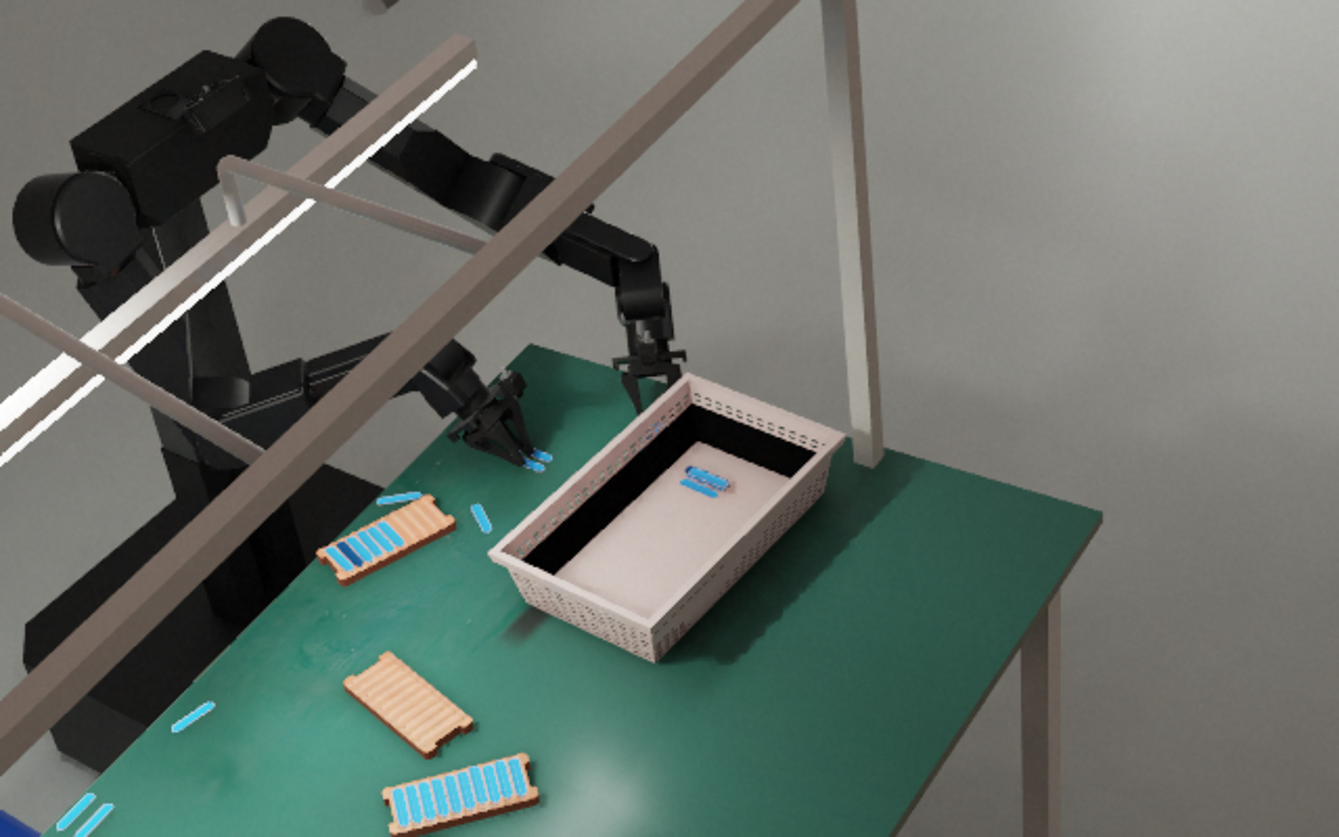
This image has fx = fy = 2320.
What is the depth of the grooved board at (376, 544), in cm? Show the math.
Real size ~ 16.6 cm
Edge pixels: (332, 567), (442, 512)
Size in the image = sqrt((442 - 332)**2 + (567 - 512)**2) = 123 px
Distance = focal length * real size / size in the image = 2320 * 16.6 / 123 = 313.1 cm
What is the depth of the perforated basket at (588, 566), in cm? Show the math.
Real size ~ 25.9 cm
Edge pixels: (609, 441), (742, 575)
Size in the image = sqrt((742 - 609)**2 + (575 - 441)**2) = 189 px
Distance = focal length * real size / size in the image = 2320 * 25.9 / 189 = 317.9 cm
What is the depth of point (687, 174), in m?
5.019
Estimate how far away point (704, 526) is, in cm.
305.4
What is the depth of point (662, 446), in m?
3.133
